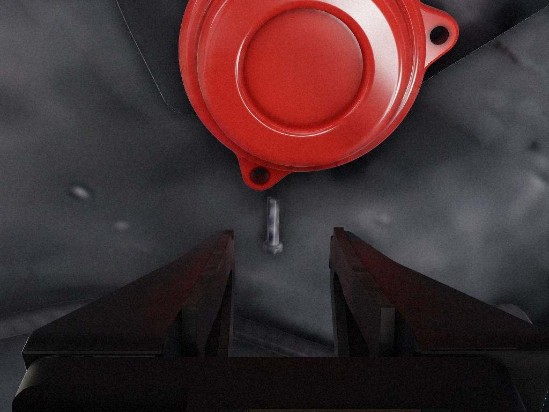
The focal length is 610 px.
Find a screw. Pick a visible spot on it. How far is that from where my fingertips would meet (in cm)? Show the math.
Where the fingertips would meet: at (282, 248), depth ≈ 16.8 cm
Screw: at (271, 245), depth ≈ 19.4 cm
Ahead = object depth − fingertip depth = 19.4 − 16.8 = 2.6 cm
Right of the fingertips ≈ -0.3 cm
Down from the fingertips ≈ 0.1 cm
Distance = √(ahead² + right² + down²) = √(2.6² + (-0.3)² + 0.1²) = 2.6 cm
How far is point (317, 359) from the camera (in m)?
0.09
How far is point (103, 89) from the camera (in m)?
0.18
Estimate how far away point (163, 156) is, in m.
0.19
